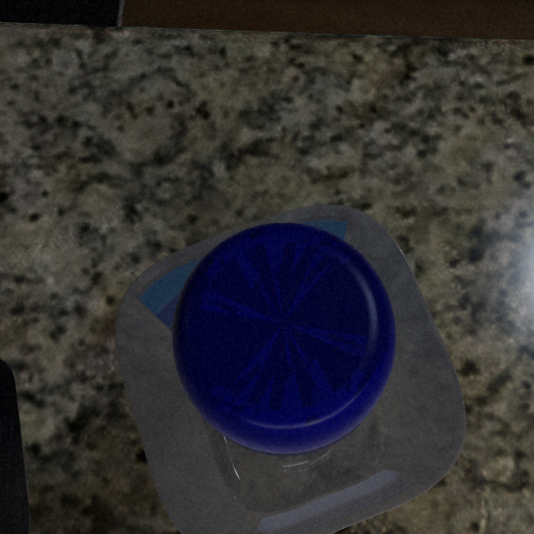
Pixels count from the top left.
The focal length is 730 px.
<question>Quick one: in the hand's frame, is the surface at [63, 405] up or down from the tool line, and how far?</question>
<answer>down by 0.087 m</answer>
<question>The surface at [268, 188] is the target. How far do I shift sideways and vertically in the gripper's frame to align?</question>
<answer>left by 0.007 m, then down by 0.015 m</answer>
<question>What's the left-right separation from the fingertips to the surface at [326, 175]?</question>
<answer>right by 0.016 m</answer>
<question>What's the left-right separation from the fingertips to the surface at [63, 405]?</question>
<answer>left by 0.081 m</answer>
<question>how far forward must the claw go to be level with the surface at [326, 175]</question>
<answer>about 0.218 m</answer>
